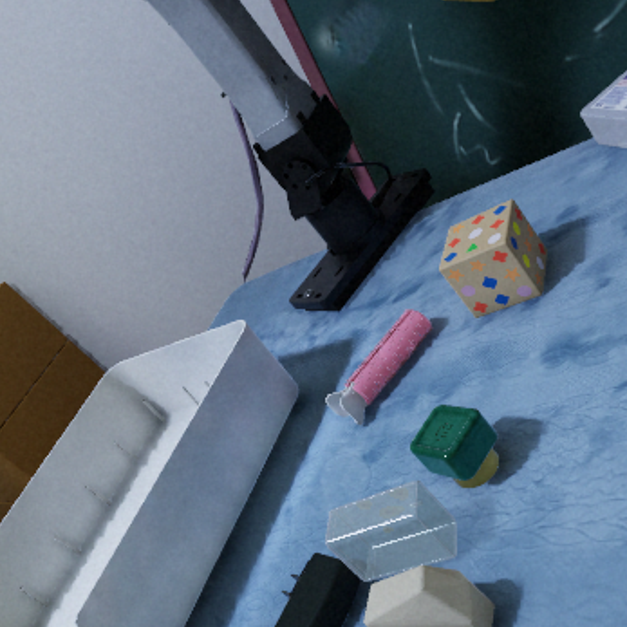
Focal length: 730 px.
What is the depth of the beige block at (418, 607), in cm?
38.2
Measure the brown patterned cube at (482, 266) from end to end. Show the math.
Actual span ≈ 8.1 cm
Endpoints: (448, 282), (541, 240)
Apparent span = √((541 - 448)² + (282 - 240)²) = 102 px
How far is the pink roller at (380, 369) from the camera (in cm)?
59.5
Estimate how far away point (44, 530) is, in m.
0.738
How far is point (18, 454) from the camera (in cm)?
208.3
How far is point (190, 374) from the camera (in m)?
0.762
